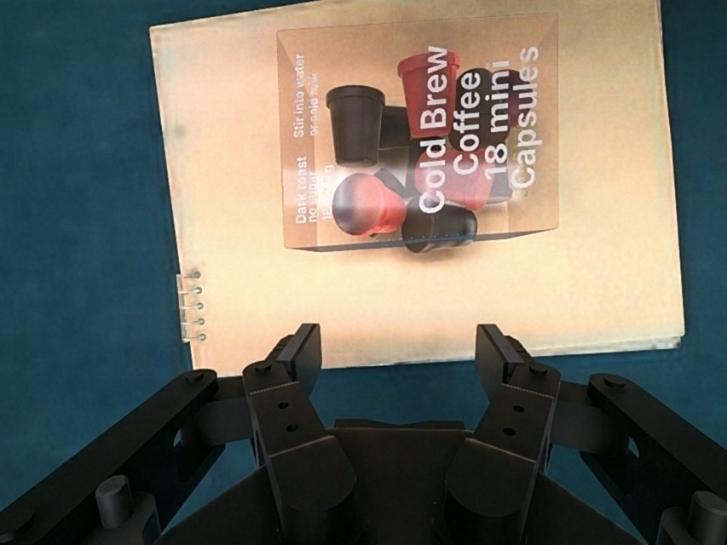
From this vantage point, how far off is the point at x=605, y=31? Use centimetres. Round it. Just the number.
20
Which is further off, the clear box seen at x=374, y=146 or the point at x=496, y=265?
point at x=496, y=265
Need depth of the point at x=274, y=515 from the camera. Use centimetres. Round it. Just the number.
6
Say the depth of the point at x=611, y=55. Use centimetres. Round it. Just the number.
20
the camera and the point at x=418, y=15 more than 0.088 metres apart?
yes
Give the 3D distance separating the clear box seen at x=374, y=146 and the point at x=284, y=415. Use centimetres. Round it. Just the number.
11
